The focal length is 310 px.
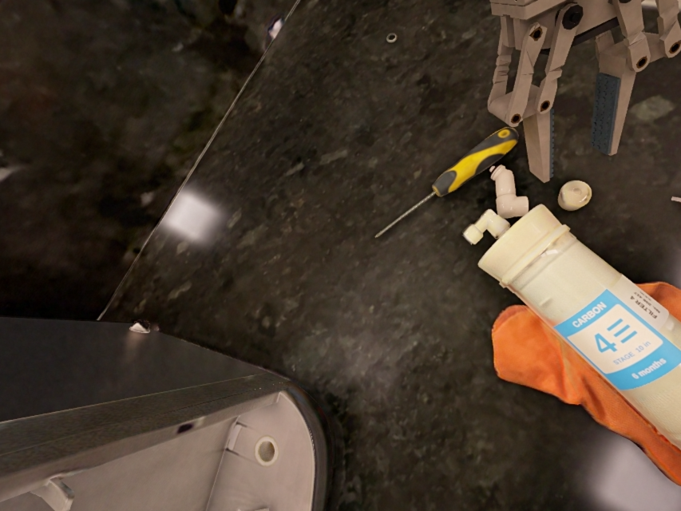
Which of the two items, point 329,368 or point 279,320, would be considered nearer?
point 329,368

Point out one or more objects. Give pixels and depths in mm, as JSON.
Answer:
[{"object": "yellow black screwdriver", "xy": [489, 156], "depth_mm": 263}, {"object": "white plastic connector fitting", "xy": [504, 196], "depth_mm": 253}, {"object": "cream water filter cartridge", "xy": [528, 255], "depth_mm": 197}, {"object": "small cream plastic cap", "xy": [580, 194], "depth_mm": 232}]

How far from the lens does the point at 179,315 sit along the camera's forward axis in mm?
357

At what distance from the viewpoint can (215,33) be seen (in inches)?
14.06

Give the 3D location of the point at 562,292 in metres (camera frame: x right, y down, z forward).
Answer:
(0.142, 0.024, 0.188)

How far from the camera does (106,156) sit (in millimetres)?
327

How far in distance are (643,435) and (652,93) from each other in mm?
274

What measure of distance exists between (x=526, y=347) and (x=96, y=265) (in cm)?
43.4

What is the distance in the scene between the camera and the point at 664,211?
224mm

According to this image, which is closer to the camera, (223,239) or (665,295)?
(665,295)

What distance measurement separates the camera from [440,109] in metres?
0.312

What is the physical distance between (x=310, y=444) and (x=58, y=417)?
0.152 m

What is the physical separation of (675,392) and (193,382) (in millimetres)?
291

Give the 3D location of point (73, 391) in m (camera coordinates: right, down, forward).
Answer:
(-0.131, 0.067, 0.167)

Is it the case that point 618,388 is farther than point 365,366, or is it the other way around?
point 365,366

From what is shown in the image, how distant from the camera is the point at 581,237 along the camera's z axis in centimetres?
24.0

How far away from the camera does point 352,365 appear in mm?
279

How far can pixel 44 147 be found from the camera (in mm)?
288
